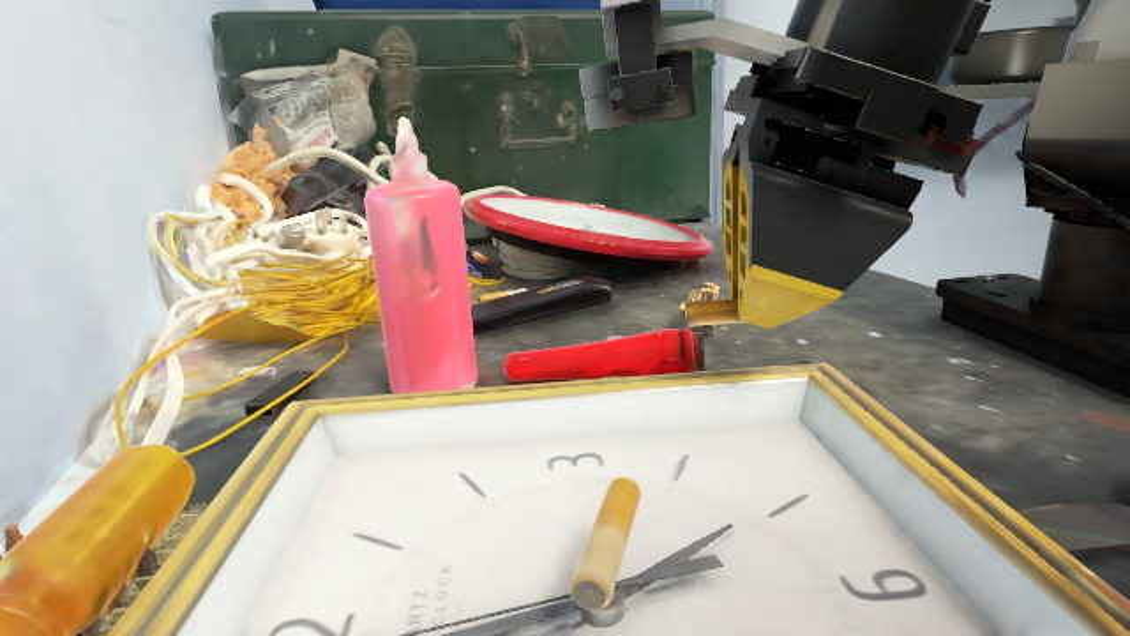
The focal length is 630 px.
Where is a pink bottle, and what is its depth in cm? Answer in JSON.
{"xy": [406, 246], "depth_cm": 34.2}
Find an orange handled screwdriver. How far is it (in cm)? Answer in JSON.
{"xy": [147, 488], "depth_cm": 21.8}
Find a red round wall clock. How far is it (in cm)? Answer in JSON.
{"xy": [595, 223], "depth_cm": 66.4}
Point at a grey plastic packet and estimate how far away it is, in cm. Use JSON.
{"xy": [336, 108], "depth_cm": 67.0}
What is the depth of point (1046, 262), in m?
0.386
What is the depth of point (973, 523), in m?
0.183
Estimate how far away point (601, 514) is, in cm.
17.7
